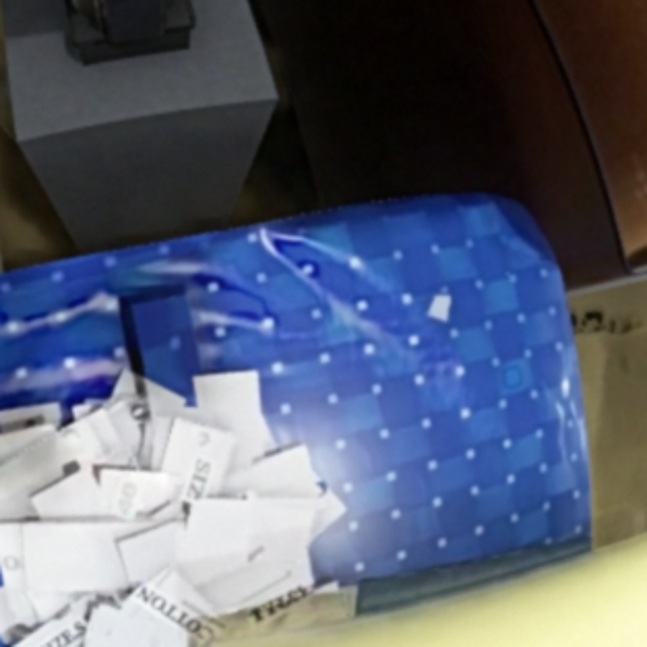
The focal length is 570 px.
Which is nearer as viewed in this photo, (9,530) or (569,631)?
(9,530)

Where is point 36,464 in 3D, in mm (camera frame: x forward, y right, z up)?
(228, -128, -63)

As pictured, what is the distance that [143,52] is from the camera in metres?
0.28

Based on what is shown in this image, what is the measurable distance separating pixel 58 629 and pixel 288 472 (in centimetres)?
13.4

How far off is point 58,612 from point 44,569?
0.96 inches

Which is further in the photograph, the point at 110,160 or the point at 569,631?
the point at 110,160

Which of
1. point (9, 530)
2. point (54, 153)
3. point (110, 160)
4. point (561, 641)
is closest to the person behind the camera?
point (9, 530)

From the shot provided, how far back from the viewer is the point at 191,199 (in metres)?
0.43

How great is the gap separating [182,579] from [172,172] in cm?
25.8

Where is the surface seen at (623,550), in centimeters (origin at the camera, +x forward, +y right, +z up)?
(29.4, 18.7, -12.2)

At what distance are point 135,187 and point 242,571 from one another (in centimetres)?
26.2

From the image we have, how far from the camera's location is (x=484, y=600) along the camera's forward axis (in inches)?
10.03

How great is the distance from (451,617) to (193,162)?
0.30m

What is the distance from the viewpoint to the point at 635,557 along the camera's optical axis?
0.949 feet

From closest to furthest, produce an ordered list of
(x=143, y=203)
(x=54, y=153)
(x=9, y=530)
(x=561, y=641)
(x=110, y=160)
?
(x=9, y=530)
(x=561, y=641)
(x=54, y=153)
(x=110, y=160)
(x=143, y=203)

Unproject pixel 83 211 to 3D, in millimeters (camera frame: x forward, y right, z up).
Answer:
(390, -172, 86)

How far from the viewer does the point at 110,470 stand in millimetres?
235

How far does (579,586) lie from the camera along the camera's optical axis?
268 mm

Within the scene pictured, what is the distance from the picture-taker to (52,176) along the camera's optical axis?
31.2 centimetres

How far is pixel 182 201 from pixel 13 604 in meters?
0.32

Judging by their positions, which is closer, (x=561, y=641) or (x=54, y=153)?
(x=561, y=641)

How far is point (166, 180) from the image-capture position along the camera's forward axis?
37.7 cm

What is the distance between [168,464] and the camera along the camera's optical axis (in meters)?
0.24
